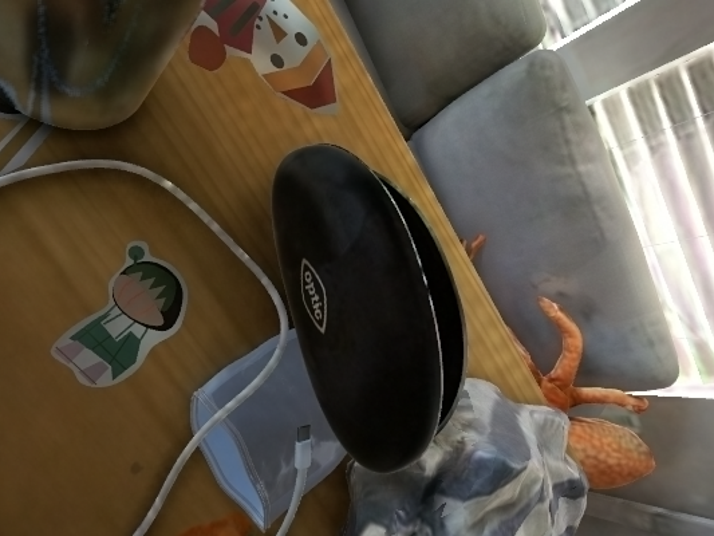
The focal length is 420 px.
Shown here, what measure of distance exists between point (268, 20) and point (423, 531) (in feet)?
0.984

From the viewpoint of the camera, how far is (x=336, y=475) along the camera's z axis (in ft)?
0.783

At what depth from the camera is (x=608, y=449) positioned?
3.086 ft

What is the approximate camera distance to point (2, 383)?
0.154m

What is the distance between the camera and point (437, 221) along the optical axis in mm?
335

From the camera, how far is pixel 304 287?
0.194 m

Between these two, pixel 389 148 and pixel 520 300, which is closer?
pixel 389 148

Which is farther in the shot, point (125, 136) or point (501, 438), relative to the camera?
point (501, 438)

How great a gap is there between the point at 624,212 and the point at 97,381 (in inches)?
42.64

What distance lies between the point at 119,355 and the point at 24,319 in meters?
0.038

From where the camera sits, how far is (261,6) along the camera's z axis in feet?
0.865

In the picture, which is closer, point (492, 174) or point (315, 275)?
point (315, 275)

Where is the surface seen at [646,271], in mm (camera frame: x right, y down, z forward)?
(655, 8, 995)

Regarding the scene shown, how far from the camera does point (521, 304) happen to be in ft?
3.665

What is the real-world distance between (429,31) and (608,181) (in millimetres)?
533

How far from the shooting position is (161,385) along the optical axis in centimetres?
18.9

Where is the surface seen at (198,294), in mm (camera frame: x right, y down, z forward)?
(-79, 13, 207)
